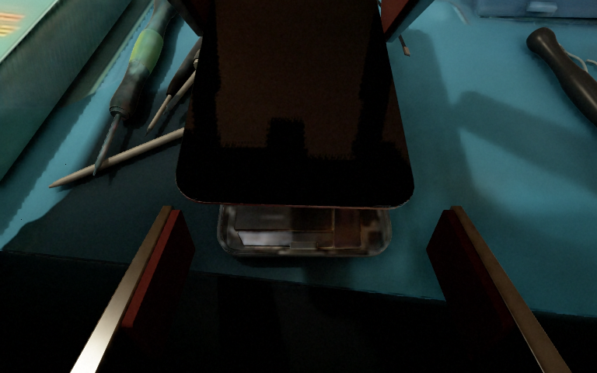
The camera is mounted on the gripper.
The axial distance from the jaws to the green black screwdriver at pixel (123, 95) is 8 cm.
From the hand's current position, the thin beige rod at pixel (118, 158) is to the left.
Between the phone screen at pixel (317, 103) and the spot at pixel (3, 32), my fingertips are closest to the phone screen at pixel (317, 103).
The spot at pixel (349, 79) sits 6 cm from the gripper's fingertips.
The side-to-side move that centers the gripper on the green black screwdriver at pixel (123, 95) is 10 cm to the left.
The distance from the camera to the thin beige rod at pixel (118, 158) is 16 cm.
